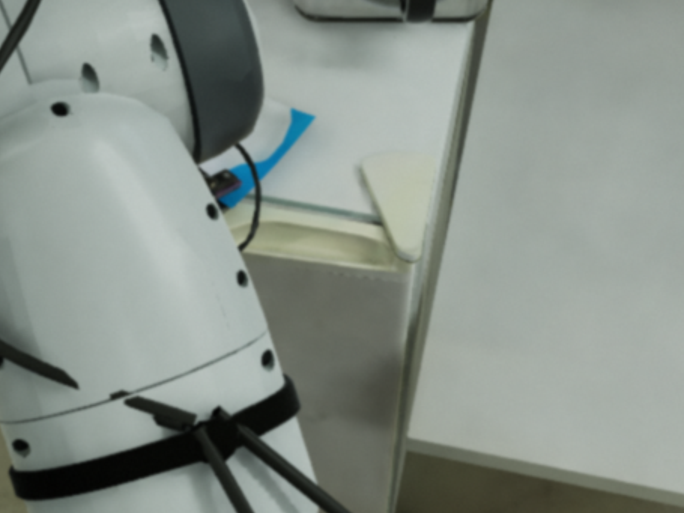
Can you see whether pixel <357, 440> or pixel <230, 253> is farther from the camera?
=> pixel <357, 440>
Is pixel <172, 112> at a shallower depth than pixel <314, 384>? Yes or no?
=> yes
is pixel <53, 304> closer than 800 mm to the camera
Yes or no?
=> yes
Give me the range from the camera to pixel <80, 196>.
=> 452 mm
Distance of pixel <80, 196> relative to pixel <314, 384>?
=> 977 mm
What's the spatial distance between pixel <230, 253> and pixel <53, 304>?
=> 72 mm
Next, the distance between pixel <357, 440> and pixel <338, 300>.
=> 308 mm
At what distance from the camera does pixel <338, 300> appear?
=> 1260 mm
